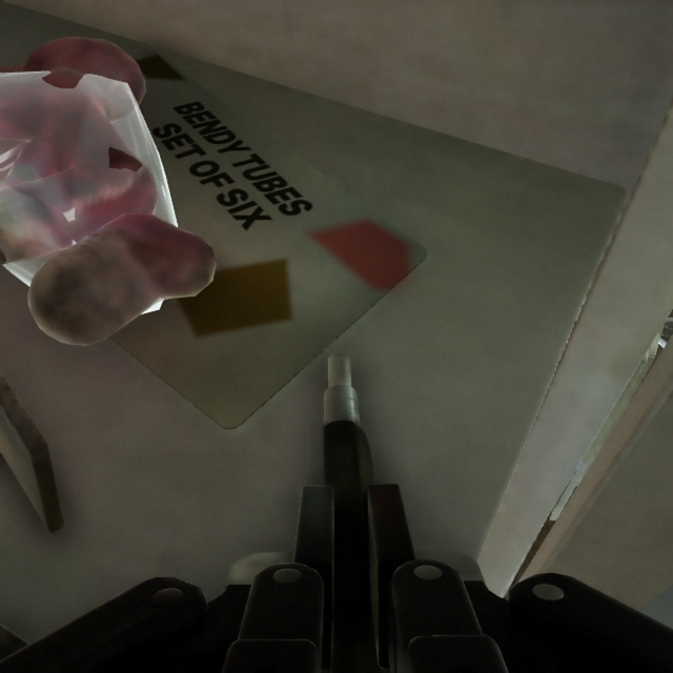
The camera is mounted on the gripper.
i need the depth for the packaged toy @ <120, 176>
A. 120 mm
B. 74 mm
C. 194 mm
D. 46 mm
C. 194 mm
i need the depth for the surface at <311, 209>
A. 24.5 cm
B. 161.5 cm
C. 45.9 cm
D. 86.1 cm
A. 24.5 cm
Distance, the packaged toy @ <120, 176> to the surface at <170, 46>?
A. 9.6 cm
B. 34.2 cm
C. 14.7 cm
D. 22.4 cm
C. 14.7 cm
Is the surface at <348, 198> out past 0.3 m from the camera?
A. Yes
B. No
B. No
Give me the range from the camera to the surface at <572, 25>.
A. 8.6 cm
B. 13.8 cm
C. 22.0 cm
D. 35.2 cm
C. 22.0 cm
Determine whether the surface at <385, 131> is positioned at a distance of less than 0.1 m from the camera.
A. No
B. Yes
A. No
